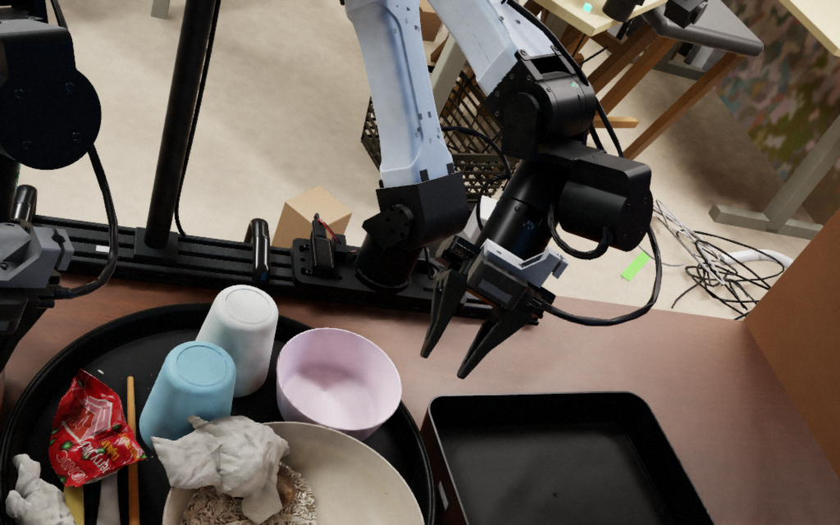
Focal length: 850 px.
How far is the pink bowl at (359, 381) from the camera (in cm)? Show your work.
Real size ≈ 11.9 cm
Opposite edges: (276, 365), (401, 398)
Size in the image = √((401 − 276)² + (398 − 365)²) = 129 px
Distance from the camera = focal length × real size / size in the image = 850 × 11.9 / 129 = 78.4 cm
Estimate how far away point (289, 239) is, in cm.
196.8
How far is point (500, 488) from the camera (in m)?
0.817
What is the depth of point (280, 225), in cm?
196.9
